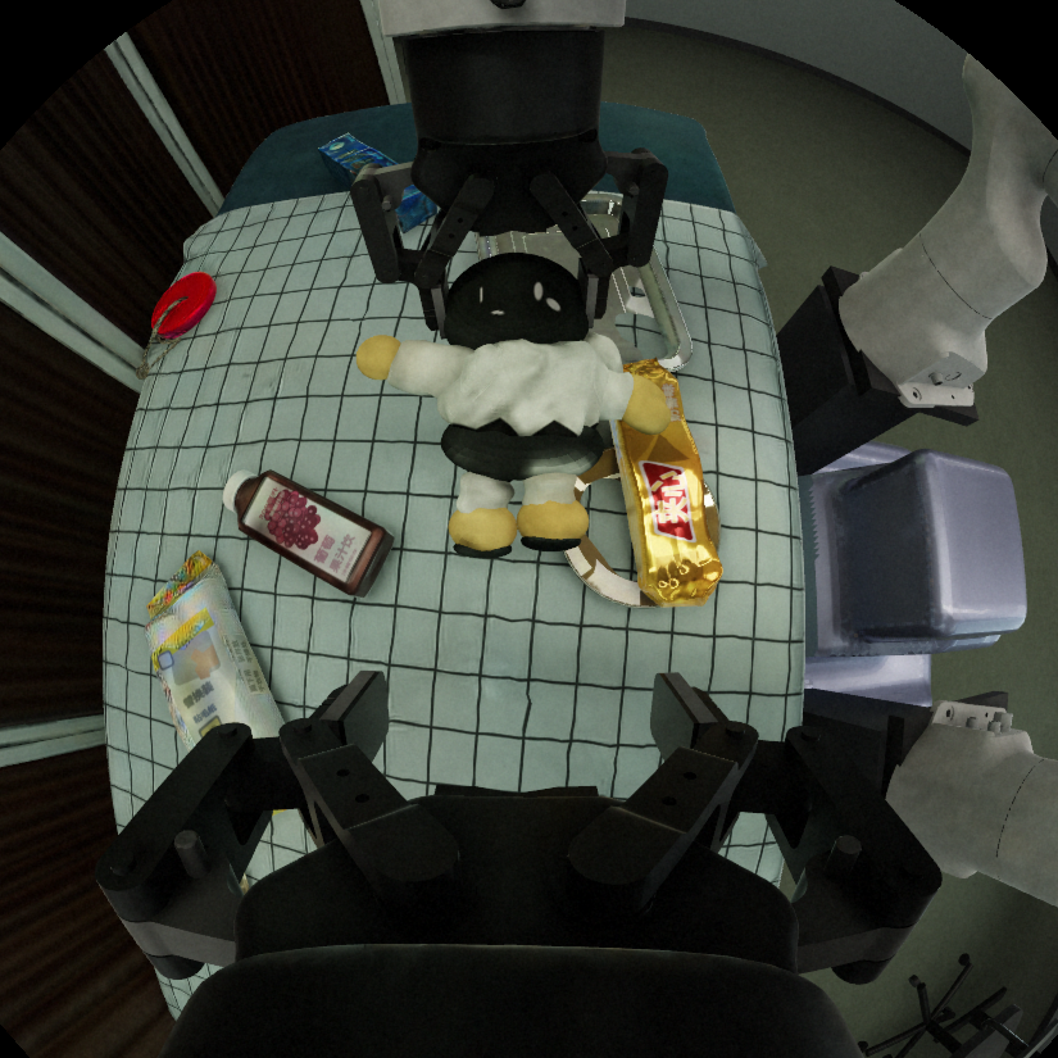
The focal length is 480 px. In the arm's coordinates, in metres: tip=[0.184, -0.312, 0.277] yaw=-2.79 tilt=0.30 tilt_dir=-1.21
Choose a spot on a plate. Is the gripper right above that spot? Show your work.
Plate: pixel (598, 580)
Where the gripper would land: (522, 657)
Error right in the picture: about 0.057 m
Error up in the picture: about 0.060 m
Picture right, in the arm's axes = (cos(yaw), sin(yaw)) = (cos(-2.79), sin(-2.79)) = (-0.939, -0.344)
Picture up, in the arm's axes = (-sin(yaw), cos(yaw)) = (0.344, -0.939)
Move = error right * picture right + error up * picture up = 0.057 * (-0.939, -0.344) + 0.060 * (0.344, -0.939) = (-0.033, -0.076) m
Target = tip + move = (0.184, -0.312) + (-0.033, -0.076) = (0.151, -0.388) m
Distance to move = sqrt((-0.033)^2 + (-0.076)^2) = 0.083 m
Lined up (within 0.02 m)? 0.083 >= 0.02, so no
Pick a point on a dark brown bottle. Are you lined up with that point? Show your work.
Dark brown bottle: pixel (278, 508)
Where the gripper would land: (522, 657)
Error right in the picture: about -0.193 m
Error up in the picture: about 0.111 m
Picture right, in the arm's axes = (cos(yaw), sin(yaw)) = (cos(-2.79), sin(-2.79)) = (-0.939, -0.344)
Picture up, in the arm's axes = (-sin(yaw), cos(yaw)) = (0.344, -0.939)
Move = error right * picture right + error up * picture up = -0.193 * (-0.939, -0.344) + 0.111 * (0.344, -0.939) = (0.219, -0.038) m
Target = tip + move = (0.184, -0.312) + (0.219, -0.038) = (0.403, -0.350) m
Distance to move = sqrt(0.219^2 + (-0.038)^2) = 0.222 m
Lined up (within 0.02 m)? 0.222 >= 0.02, so no
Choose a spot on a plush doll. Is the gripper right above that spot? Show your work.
Plush doll: pixel (537, 341)
Where the gripper would land: (522, 657)
Error right in the picture: about 0.006 m
Error up in the picture: about 0.161 m
Picture right, in the arm's axes = (cos(yaw), sin(yaw)) = (cos(-2.79), sin(-2.79)) = (-0.939, -0.344)
Picture up, in the arm's axes = (-sin(yaw), cos(yaw)) = (0.344, -0.939)
Move = error right * picture right + error up * picture up = 0.006 * (-0.939, -0.344) + 0.161 * (0.344, -0.939) = (0.050, -0.153) m
Target = tip + move = (0.184, -0.312) + (0.050, -0.153) = (0.234, -0.465) m
Distance to move = sqrt(0.050^2 + (-0.153)^2) = 0.161 m
Lined up (within 0.02 m)? 0.161 >= 0.02, so no
